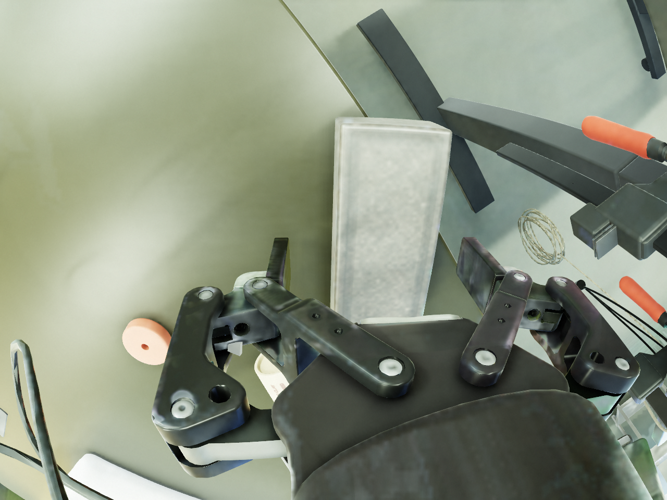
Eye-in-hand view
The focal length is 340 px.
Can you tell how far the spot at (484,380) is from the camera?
about 3.0 in

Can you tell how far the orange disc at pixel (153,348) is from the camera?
about 8.2 in

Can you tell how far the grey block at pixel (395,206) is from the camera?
about 6.1 in

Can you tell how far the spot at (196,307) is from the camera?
about 4.1 in

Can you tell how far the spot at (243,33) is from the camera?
about 5.4 in

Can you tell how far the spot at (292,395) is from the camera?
about 3.1 in

